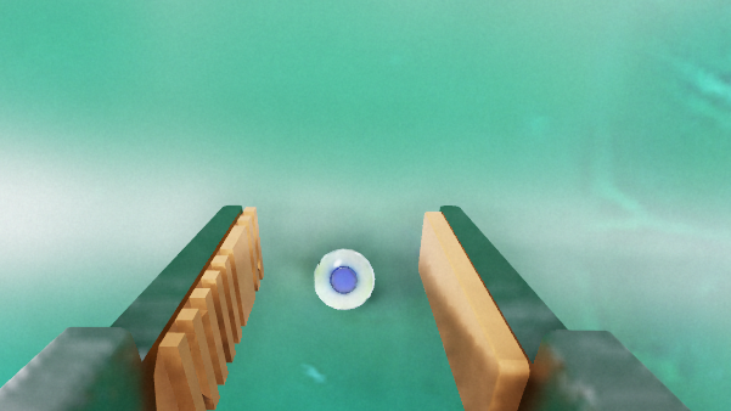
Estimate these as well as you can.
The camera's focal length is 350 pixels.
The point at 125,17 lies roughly 7.5 cm from the fingertips.
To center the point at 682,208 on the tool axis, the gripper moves 8.2 cm right and 0.2 cm up.
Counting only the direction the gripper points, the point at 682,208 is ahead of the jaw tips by 1.3 cm.
